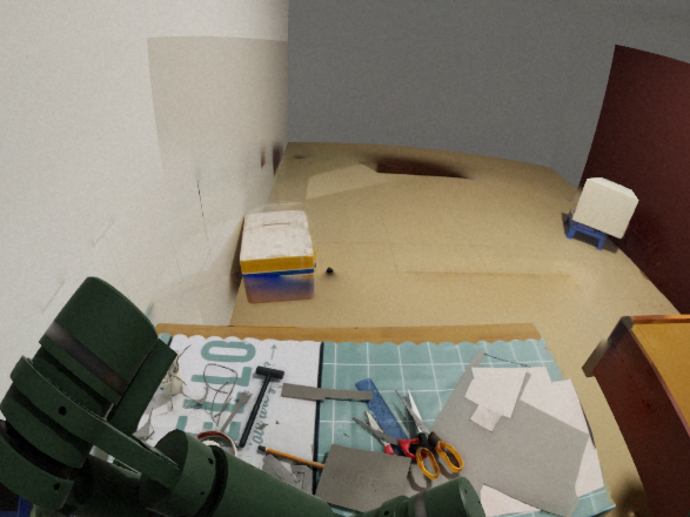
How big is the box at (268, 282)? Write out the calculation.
True span ≈ 39.4 cm
Edges: (244, 285), (314, 279)
Span in pixels = sqrt((314 - 244)^2 + (285 - 279)^2) = 70 px
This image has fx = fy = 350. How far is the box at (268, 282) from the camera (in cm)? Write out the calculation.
Distance from the camera = focal length * true span / span in pixels = 350 * 39.4 / 70 = 197.0 cm
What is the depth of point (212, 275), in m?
1.519
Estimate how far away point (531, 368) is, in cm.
64.7
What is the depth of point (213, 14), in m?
1.104
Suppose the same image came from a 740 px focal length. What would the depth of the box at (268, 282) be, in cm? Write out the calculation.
Distance from the camera = focal length * true span / span in pixels = 740 * 39.4 / 70 = 416.5 cm
